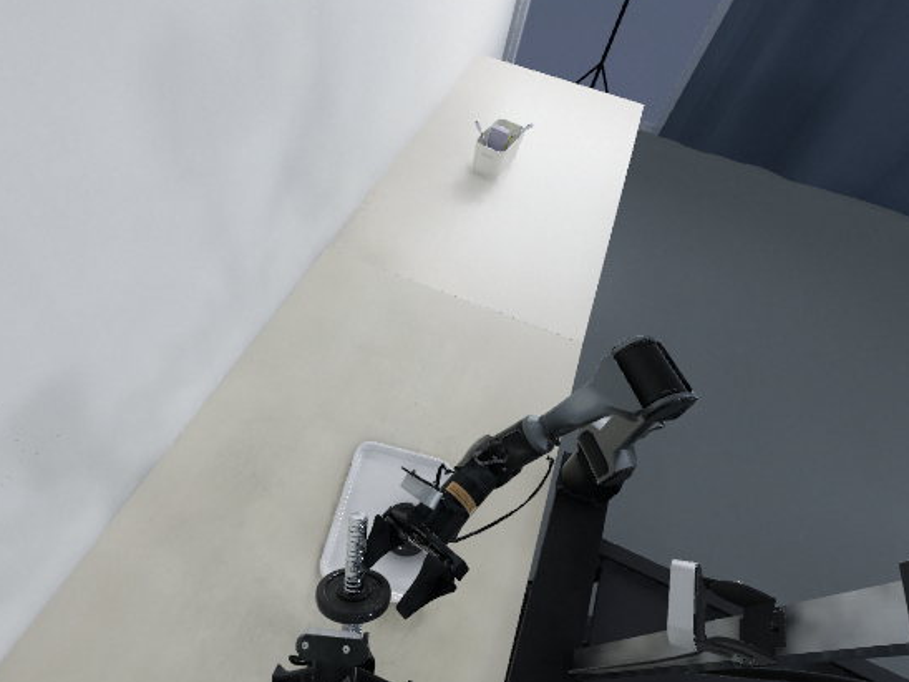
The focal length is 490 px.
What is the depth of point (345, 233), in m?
1.351
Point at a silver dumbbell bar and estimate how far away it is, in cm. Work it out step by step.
Location: (350, 581)
Endpoints: (353, 595), (358, 511)
Size in pixels = sqrt((358 - 353)**2 + (595 - 511)**2) = 84 px
True size ~ 10.2 cm
Depth = focal length * true size / size in pixels = 490 * 10.2 / 84 = 59.5 cm
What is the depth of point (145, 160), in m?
0.630
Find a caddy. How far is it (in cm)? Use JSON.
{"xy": [496, 166], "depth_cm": 154.2}
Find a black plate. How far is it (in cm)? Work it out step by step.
Location: (329, 589)
Endpoints: (315, 595), (391, 595)
Size in pixels = 391 - 315 = 76 px
True size ~ 9.3 cm
Depth = focal length * true size / size in pixels = 490 * 9.3 / 76 = 60.0 cm
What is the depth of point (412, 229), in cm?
139.0
